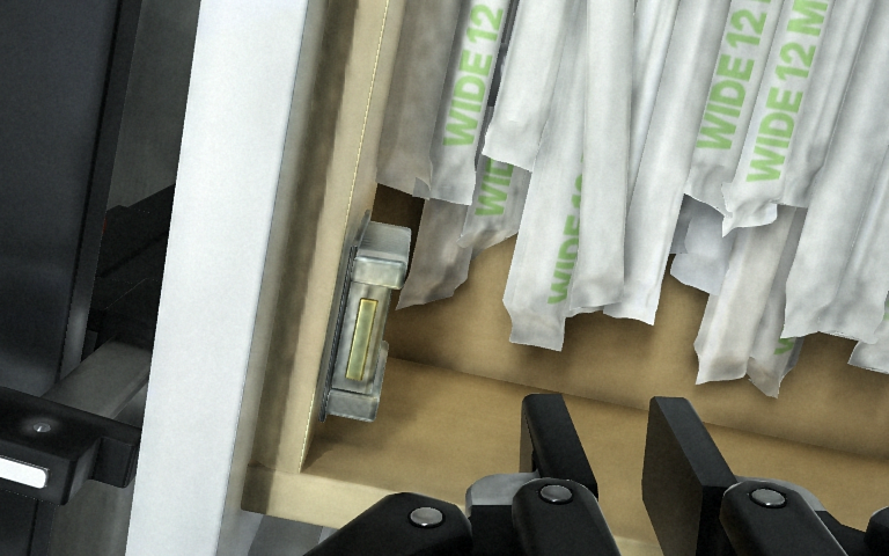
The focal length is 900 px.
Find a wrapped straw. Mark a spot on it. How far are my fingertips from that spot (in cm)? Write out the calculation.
Where the fingertips would meet: at (599, 442), depth ≈ 17.0 cm
Wrapped straw: at (597, 235), depth ≈ 23.1 cm
Ahead = object depth - fingertip depth = 23.1 - 17.0 = 6.1 cm
Right of the fingertips ≈ 1.0 cm
Down from the fingertips ≈ -4.2 cm
Straight-line distance = √(ahead² + right² + down²) = √(6.1² + 1.0² + (-4.2)²) = 7.5 cm
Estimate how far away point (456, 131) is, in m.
0.235
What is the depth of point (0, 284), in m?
0.244
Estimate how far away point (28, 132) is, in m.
0.234
